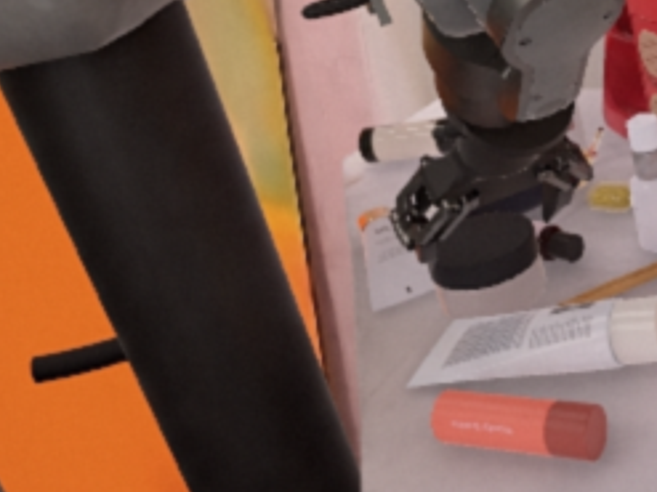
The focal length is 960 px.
- The surface at x=121, y=299 to the surface at x=214, y=445, how far?
- 5.2 inches.
- is the camera less than 60 inches away from the round jar at x=522, y=293
- Yes.
- Work out how far the large white tube at x=567, y=349 is from the camera's viewpoint.
- 22.7 inches.
- Along the viewing direction, how far away is the surface at x=142, y=296?
- 27.6 inches.
- Find the depth of the surface at x=200, y=283.
- 27.5 inches.
- Checking: how far is the surface at x=214, y=445 from my camera right now?
- 29.6 inches.
- Can you tell how far the surface at x=121, y=299 is from the camera?
- 28.0 inches.
